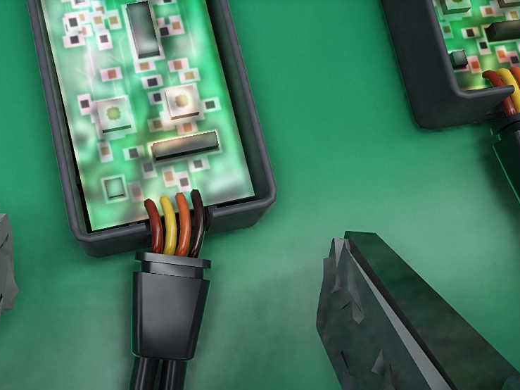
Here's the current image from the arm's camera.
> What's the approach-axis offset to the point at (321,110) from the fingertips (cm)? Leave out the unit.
4.2
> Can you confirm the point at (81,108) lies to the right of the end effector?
no
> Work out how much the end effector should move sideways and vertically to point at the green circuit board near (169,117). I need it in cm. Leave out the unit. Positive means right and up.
[-0.1, 1.8]
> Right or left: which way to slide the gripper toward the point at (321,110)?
right
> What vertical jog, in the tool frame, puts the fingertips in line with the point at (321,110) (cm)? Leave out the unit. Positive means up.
1.7
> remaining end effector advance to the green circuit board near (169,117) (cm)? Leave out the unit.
2.9
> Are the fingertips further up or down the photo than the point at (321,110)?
down
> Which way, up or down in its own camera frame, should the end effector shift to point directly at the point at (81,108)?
up
